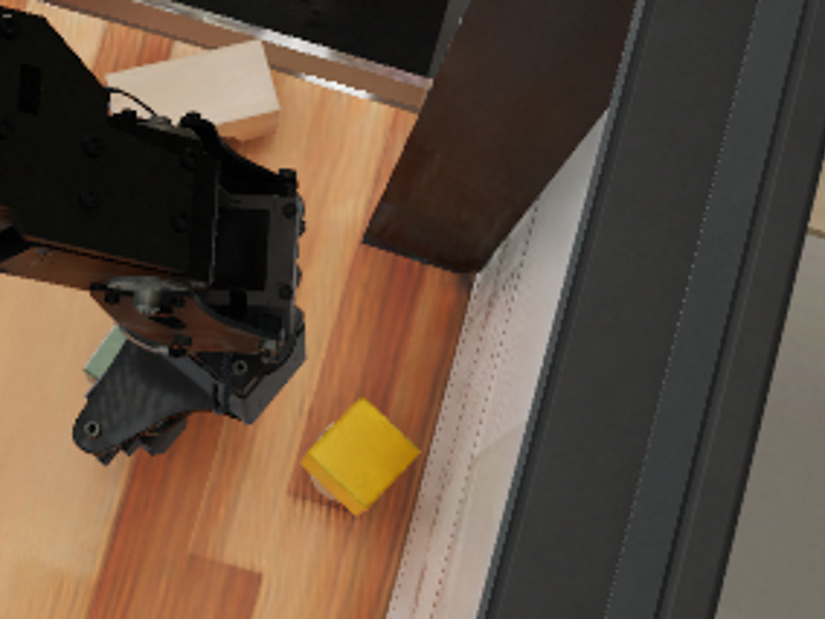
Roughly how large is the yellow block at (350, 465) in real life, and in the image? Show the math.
Physical size ≈ 3.2 cm
Opposite edges: (328, 488), (392, 424)
Size in pixels = √((392 - 328)² + (488 - 424)²) = 91 px
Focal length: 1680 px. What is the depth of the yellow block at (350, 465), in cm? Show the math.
Distance = focal length × physical size / size in pixels = 1680 × 3.2 / 91 = 59.1 cm
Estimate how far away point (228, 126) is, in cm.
64.1
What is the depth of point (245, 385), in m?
0.464
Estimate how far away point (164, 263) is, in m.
0.383
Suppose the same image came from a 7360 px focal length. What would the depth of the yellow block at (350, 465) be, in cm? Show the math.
Distance = focal length × physical size / size in pixels = 7360 × 3.2 / 91 = 258.8 cm
